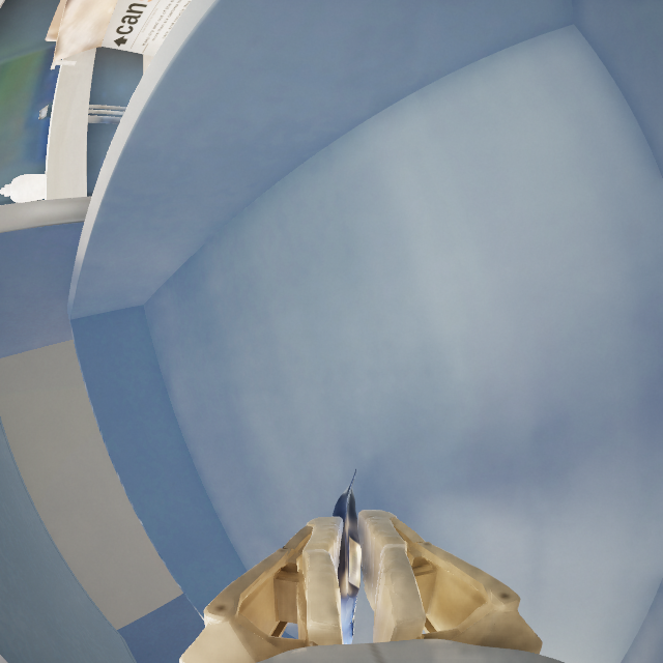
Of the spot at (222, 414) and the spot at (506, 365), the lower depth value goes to the spot at (506, 365).
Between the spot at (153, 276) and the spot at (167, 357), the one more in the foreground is the spot at (153, 276).
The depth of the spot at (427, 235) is 124mm.
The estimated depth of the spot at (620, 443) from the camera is 86mm.
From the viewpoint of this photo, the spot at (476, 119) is 98mm away.
